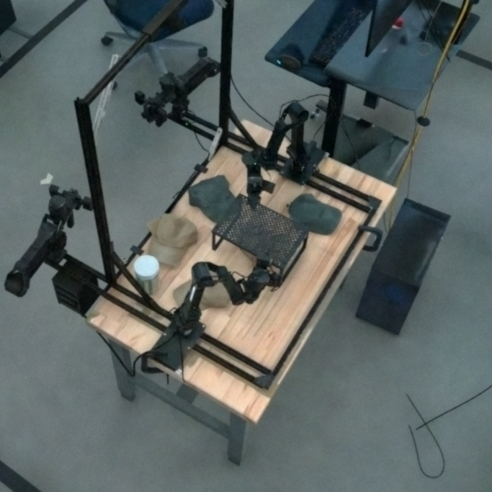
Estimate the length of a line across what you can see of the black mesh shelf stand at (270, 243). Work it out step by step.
Physical span ~ 36.0 cm
Edges: (220, 218), (298, 257)
Span in the image = sqrt((298 - 220)**2 + (257 - 218)**2) = 87 px
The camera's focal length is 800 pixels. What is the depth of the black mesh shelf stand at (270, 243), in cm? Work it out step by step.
Distance = focal length * physical span / span in the image = 800 * 36.0 / 87 = 331.0 cm
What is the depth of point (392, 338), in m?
3.962
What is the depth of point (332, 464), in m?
3.598
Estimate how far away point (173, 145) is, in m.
4.674
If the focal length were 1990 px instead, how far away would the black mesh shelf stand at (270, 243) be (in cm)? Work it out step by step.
Distance = focal length * physical span / span in the image = 1990 * 36.0 / 87 = 823.4 cm
